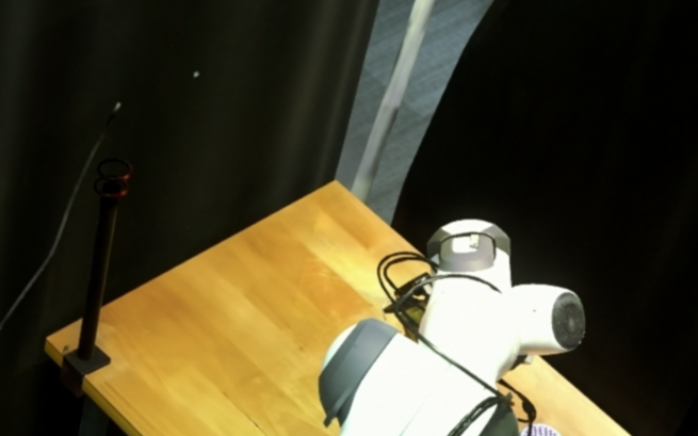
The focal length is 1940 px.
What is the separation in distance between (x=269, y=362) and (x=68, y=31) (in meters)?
0.654

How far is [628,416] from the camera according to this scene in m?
3.220

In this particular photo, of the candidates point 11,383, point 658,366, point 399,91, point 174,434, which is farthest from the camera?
point 399,91

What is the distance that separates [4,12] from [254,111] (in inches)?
27.29

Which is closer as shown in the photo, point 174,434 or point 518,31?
point 174,434

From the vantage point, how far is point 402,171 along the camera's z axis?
4.473m

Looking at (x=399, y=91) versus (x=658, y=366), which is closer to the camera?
(x=658, y=366)

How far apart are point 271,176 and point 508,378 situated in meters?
0.510

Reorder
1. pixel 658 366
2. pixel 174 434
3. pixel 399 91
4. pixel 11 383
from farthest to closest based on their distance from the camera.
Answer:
pixel 399 91, pixel 658 366, pixel 11 383, pixel 174 434

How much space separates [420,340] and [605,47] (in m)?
1.091

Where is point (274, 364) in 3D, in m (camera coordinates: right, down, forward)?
(-0.109, 0.214, 2.844)

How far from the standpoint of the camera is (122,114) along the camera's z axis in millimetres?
2656

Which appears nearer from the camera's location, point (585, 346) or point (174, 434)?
point (174, 434)

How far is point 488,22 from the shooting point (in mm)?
3031

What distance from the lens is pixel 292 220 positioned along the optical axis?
3060mm

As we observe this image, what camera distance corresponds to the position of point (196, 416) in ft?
9.012

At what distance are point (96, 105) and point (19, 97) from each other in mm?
168

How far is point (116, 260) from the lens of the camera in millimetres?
2898

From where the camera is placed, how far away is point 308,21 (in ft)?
9.400

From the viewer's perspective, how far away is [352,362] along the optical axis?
192.9 centimetres

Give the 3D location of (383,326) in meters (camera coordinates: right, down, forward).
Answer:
(0.034, 0.110, 1.958)

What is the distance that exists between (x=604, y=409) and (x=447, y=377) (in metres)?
1.370

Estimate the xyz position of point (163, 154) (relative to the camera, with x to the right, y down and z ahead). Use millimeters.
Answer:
(-267, -92, 2794)
